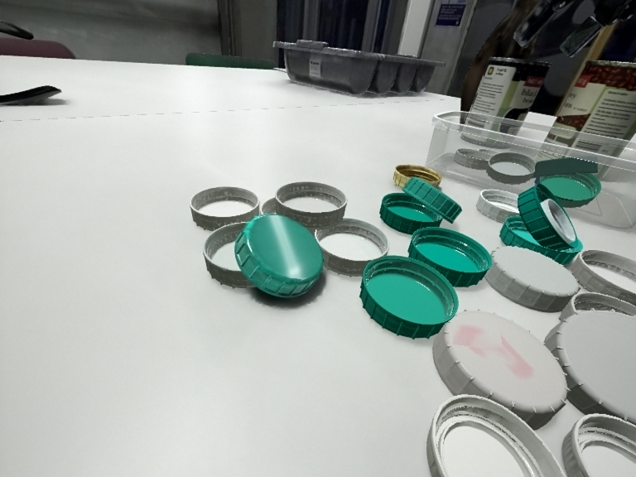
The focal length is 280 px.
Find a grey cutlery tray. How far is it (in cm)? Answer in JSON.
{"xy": [402, 71], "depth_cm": 85.0}
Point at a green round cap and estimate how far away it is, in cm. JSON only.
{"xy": [284, 273], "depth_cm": 11.1}
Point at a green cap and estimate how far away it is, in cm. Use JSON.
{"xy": [417, 301], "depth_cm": 12.6}
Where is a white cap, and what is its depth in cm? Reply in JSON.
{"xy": [464, 364], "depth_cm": 9.0}
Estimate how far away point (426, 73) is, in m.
0.96
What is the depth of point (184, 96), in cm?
49.1
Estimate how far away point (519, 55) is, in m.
0.42
